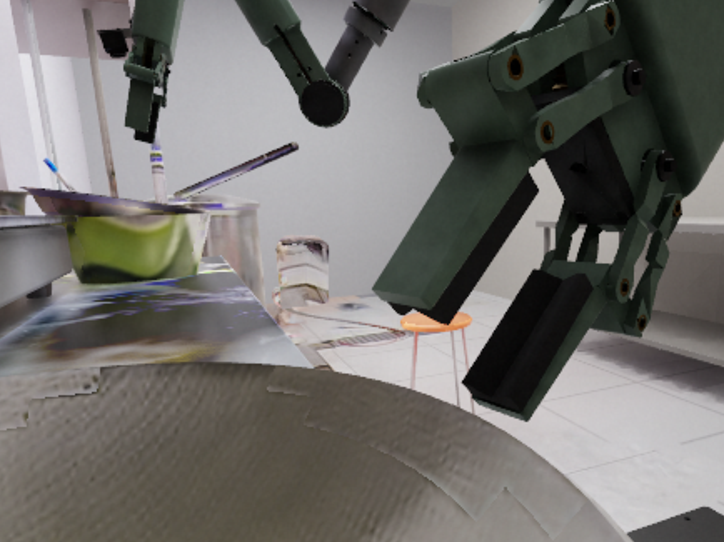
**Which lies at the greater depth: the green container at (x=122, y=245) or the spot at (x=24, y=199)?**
The spot at (x=24, y=199) lies farther out.

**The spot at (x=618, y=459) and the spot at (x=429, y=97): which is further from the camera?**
I'd go with the spot at (x=618, y=459).

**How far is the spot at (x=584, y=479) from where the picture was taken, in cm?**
About 161.5 centimetres.

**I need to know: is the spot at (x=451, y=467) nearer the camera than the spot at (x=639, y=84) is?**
Yep.

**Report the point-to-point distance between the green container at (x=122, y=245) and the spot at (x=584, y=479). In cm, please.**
Approximately 149.0 centimetres.

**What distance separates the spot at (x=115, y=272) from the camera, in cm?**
About 89.0 centimetres from the camera.

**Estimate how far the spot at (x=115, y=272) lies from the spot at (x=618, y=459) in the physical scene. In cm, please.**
165.2 centimetres or so.

